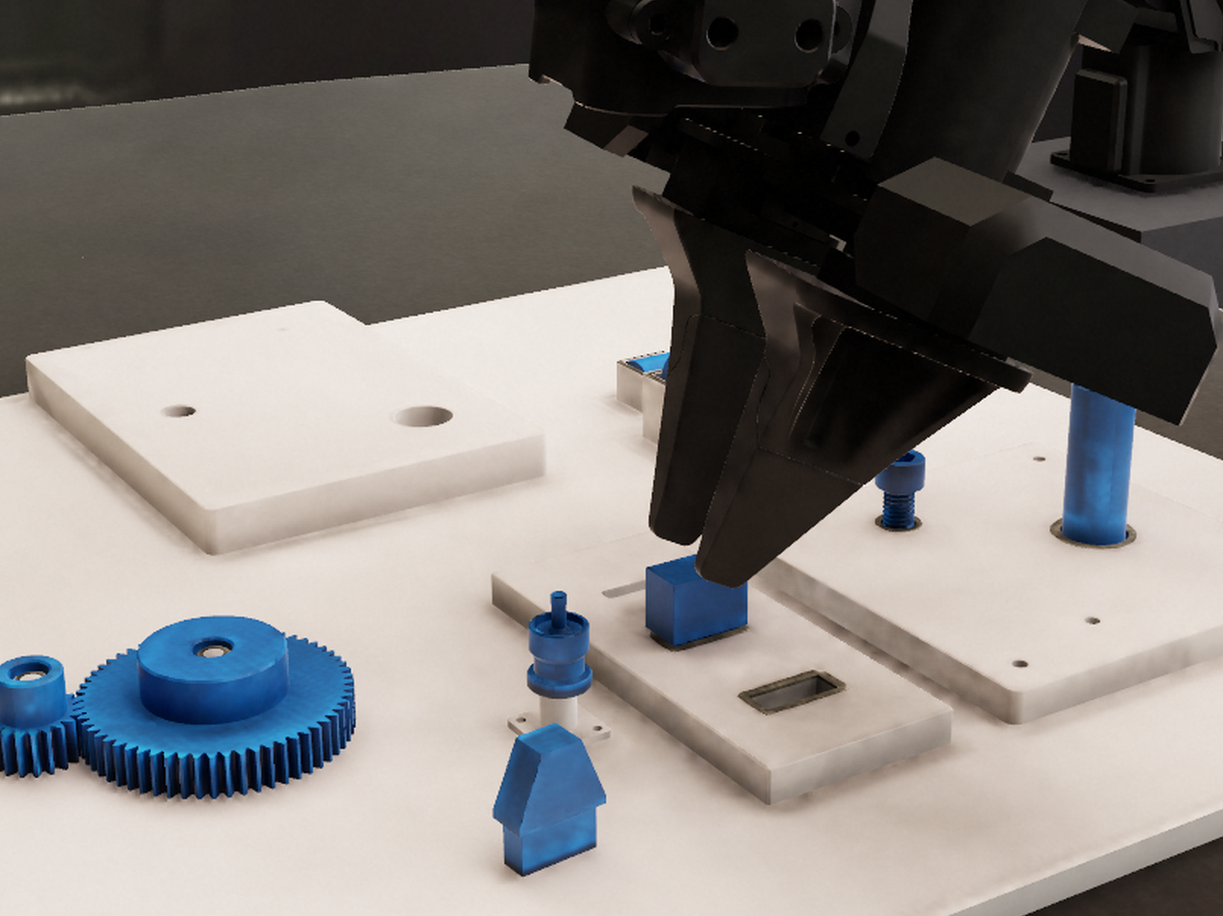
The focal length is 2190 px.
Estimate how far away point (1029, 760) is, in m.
0.472
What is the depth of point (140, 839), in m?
0.451
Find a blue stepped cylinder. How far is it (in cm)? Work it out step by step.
Location: (552, 669)
Opposite edges: (559, 591), (559, 698)
Span in pixels = 698 - 591 = 107 px
True span ≈ 2.3 cm
Distance = focal length × true span / span in pixels = 2190 × 2.3 / 107 = 47.1 cm
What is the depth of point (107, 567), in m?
0.579
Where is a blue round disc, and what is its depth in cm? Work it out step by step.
Location: (131, 717)
Opposite edges: (77, 721), (355, 692)
Span in pixels = √((355 - 77)² + (721 - 692)²) = 280 px
True span ≈ 6.1 cm
Distance = focal length × true span / span in pixels = 2190 × 6.1 / 280 = 47.7 cm
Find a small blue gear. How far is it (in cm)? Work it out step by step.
Location: (32, 743)
Opposite edges: (32, 655), (32, 774)
Span in pixels = 774 - 655 = 119 px
True span ≈ 2.6 cm
Distance = focal length × true span / span in pixels = 2190 × 2.6 / 119 = 47.8 cm
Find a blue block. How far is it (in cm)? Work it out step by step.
Location: (541, 763)
Opposite edges: (494, 817), (597, 776)
Span in pixels = √((597 - 494)² + (817 - 776)²) = 111 px
True span ≈ 2.2 cm
Distance = focal length × true span / span in pixels = 2190 × 2.2 / 111 = 43.4 cm
